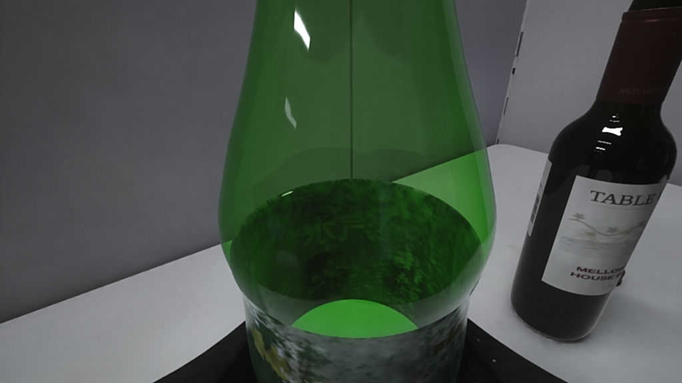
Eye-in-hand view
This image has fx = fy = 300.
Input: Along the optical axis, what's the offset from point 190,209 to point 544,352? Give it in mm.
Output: Around -109 mm
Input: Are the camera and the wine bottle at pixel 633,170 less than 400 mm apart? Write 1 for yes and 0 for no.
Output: 1
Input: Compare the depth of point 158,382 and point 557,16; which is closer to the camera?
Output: Point 158,382
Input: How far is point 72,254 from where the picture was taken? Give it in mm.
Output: Around 286 mm
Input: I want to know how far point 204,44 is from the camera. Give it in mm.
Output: Around 283 mm
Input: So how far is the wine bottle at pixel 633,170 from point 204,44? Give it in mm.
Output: Around 342 mm
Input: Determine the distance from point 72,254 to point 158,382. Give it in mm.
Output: Around 307 mm
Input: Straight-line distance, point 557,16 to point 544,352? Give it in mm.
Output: Around 570 mm
